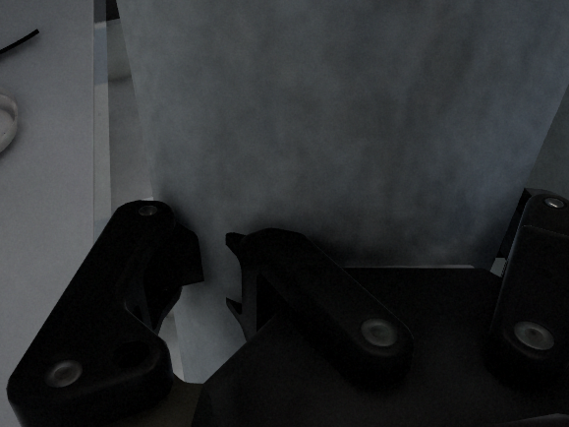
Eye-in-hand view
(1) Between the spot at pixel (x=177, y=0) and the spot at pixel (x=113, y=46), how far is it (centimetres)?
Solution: 61.8
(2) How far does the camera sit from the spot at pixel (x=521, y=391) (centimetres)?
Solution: 7.3
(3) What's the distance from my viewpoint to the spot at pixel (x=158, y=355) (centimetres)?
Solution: 7.6
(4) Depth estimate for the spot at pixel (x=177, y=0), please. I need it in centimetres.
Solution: 8.6
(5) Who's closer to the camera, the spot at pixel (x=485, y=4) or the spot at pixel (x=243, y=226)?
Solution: spot at pixel (x=485, y=4)
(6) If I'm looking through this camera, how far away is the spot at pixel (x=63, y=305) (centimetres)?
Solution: 8.4
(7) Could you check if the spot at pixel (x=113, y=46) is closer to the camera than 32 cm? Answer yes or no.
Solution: No
